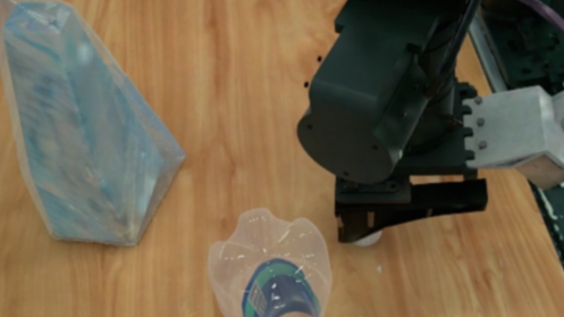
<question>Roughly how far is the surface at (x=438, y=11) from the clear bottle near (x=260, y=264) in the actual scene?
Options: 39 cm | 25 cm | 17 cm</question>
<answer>17 cm</answer>
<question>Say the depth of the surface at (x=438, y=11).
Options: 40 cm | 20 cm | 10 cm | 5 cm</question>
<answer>40 cm</answer>
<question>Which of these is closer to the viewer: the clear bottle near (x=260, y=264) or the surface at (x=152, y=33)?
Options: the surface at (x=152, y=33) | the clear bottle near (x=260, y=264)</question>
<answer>the clear bottle near (x=260, y=264)</answer>
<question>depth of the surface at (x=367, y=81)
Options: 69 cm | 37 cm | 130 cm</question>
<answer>37 cm</answer>
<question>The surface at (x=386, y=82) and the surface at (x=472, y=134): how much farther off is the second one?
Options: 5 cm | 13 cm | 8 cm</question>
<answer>13 cm</answer>
